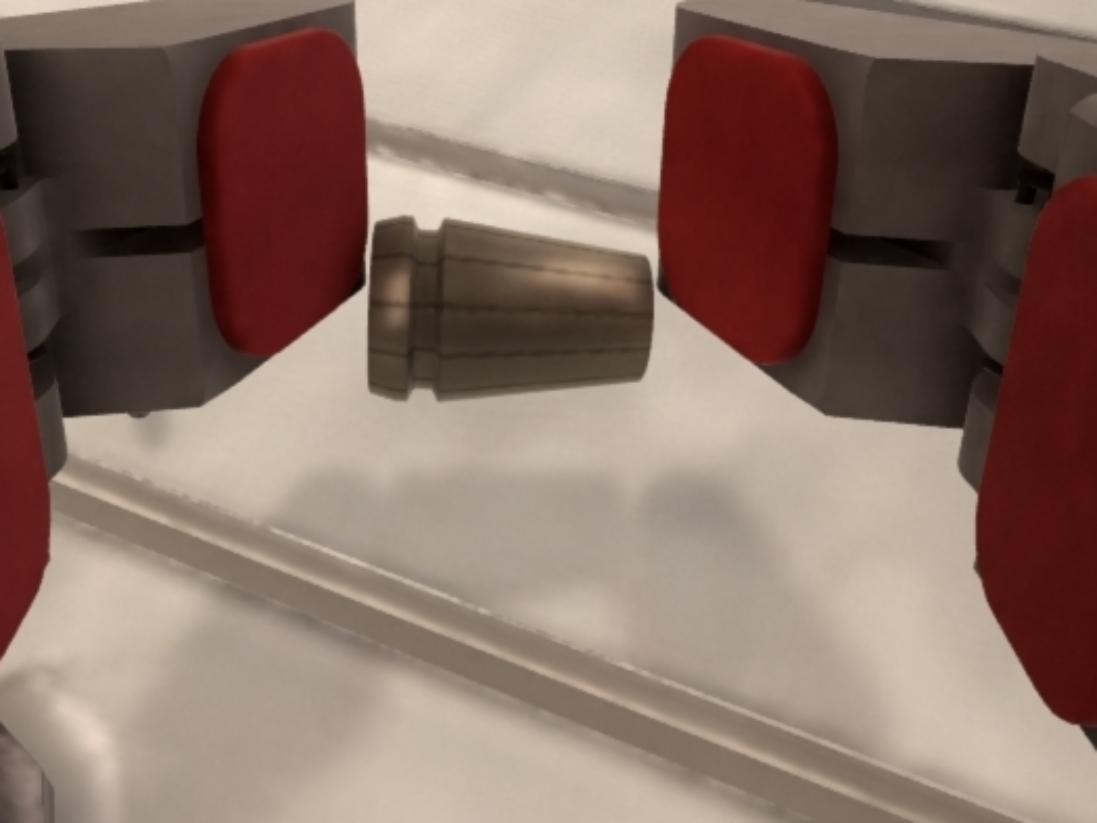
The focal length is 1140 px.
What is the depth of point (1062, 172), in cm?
7.4
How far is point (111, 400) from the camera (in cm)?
10.8
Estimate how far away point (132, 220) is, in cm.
10.1
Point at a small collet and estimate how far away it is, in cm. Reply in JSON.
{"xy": [598, 310], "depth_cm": 13.3}
